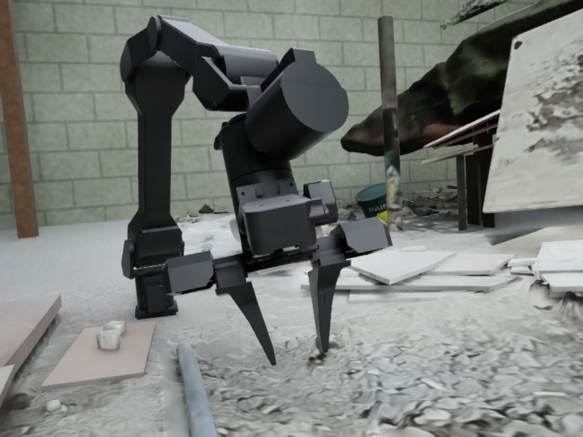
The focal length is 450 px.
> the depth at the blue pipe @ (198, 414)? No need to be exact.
approx. 36 centimetres
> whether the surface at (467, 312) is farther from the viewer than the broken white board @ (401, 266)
no
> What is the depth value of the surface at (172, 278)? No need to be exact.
approx. 34 centimetres
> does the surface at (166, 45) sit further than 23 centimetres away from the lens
yes
